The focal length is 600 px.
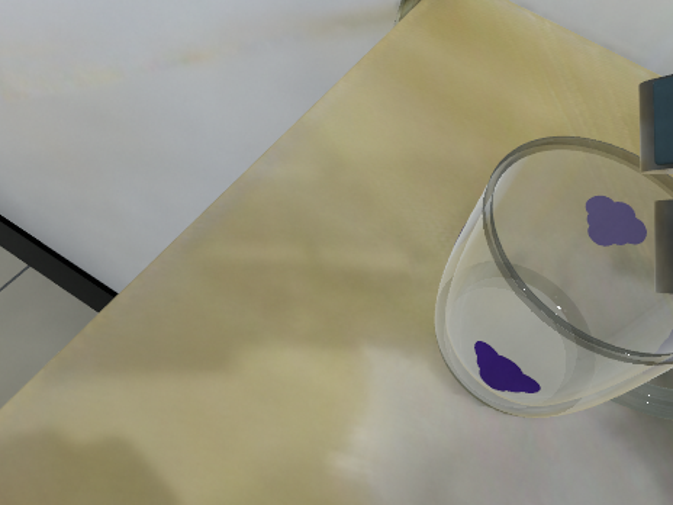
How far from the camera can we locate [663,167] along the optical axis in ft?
0.512

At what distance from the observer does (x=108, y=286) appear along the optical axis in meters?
0.912

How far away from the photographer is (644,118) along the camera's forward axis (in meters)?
0.160

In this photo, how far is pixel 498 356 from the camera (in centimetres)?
17.2

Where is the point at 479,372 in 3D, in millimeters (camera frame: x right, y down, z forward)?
(44, 36, 185)

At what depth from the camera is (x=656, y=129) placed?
155mm

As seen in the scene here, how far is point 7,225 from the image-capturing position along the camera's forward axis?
940 mm

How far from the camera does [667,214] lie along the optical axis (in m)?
0.154

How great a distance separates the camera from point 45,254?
0.937 m

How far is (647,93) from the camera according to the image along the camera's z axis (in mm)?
159
